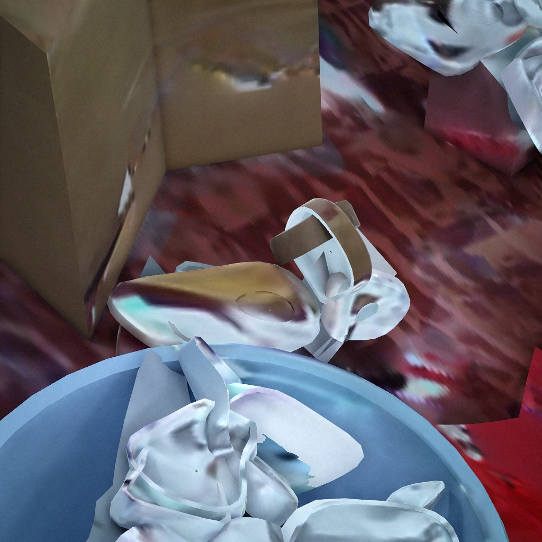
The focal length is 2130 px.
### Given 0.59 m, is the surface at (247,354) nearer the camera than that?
no

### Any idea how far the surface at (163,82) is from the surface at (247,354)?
Just about 0.27 m.

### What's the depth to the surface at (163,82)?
Somewhere near 1.51 m.

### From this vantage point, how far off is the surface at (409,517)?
Its depth is about 1.24 m.

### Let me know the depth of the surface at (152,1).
The camera is 1.46 m from the surface at (152,1).

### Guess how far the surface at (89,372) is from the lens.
Maybe 1.31 m.

